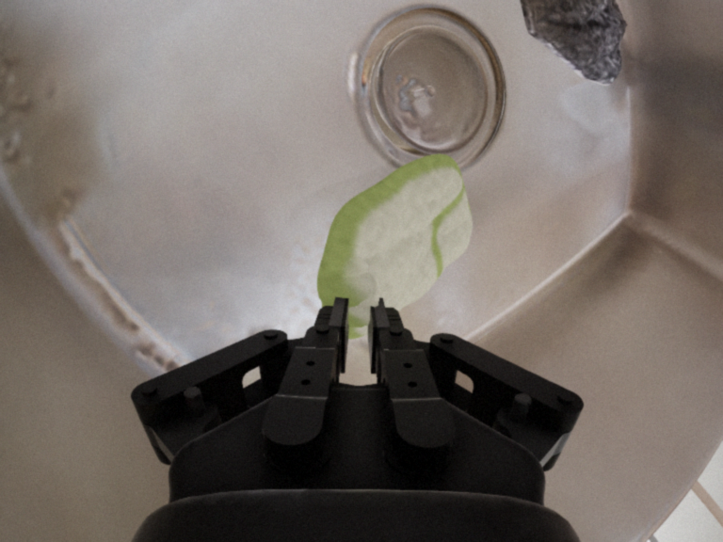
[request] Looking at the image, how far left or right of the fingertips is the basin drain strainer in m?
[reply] 0.051 m right, approximately.
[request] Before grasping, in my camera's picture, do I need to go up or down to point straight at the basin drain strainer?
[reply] I'd say up.
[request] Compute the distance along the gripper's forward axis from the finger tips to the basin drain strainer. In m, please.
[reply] Looks like 0.075 m.
